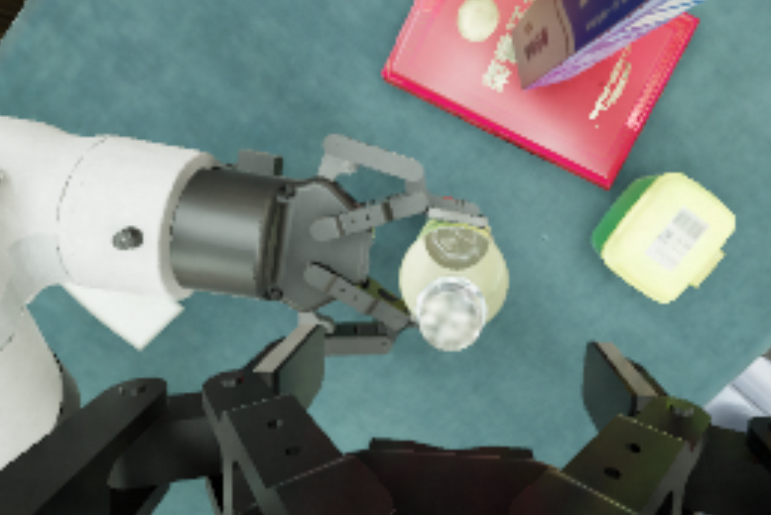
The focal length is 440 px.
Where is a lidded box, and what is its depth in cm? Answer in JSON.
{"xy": [644, 239], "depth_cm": 33.3}
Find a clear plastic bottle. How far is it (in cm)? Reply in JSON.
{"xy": [448, 251], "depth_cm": 22.7}
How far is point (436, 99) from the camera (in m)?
0.377
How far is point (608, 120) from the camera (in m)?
0.375
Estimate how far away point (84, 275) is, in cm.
22.7
